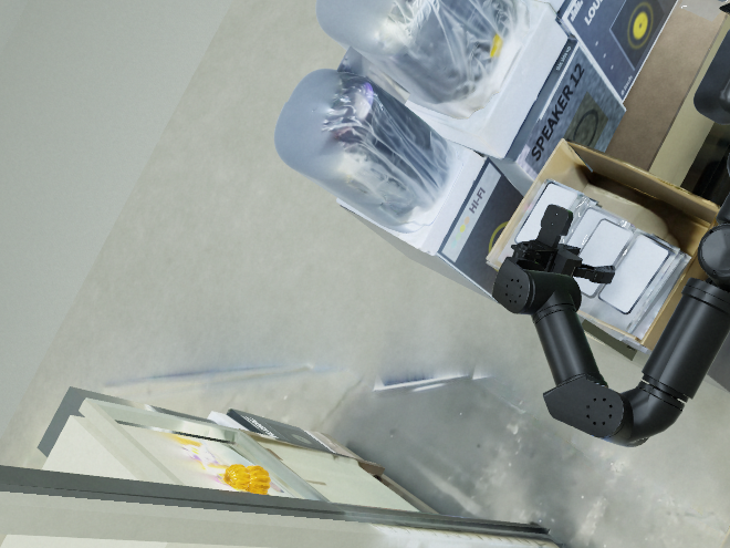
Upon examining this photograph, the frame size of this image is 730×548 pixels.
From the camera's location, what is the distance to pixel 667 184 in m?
1.79

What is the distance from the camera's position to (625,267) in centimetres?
179.5

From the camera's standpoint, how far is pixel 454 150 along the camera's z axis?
1.87 metres

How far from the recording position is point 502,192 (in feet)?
6.60

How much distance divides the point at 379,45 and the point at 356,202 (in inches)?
12.27

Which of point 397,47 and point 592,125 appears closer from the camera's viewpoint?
point 397,47

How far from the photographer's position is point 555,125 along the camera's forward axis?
1949 millimetres

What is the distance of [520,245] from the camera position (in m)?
1.60

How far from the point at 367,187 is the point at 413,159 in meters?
0.12

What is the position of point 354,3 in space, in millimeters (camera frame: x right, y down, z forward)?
(-19, -491, 1619)

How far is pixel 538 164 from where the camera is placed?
1957 millimetres

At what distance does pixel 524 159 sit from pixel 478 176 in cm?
10.5

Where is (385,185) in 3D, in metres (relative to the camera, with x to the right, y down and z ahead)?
(0.039, -0.168, 1.689)

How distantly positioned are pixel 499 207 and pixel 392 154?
447 millimetres

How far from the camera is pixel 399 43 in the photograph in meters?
1.58

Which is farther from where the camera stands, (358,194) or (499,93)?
(499,93)

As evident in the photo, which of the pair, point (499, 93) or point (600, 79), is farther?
point (600, 79)
